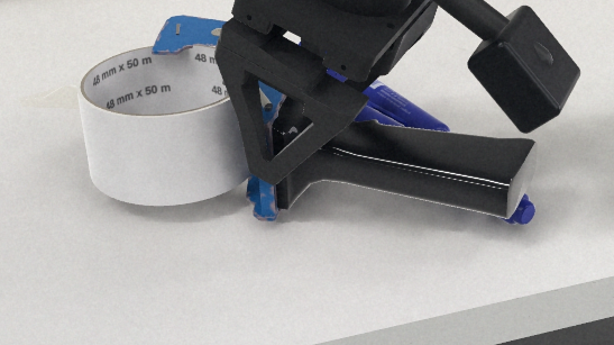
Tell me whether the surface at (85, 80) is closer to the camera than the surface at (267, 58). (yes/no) no
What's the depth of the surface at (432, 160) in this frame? 550 mm or so.
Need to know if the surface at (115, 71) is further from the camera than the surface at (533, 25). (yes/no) yes
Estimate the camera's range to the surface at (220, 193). It's 585 mm away.
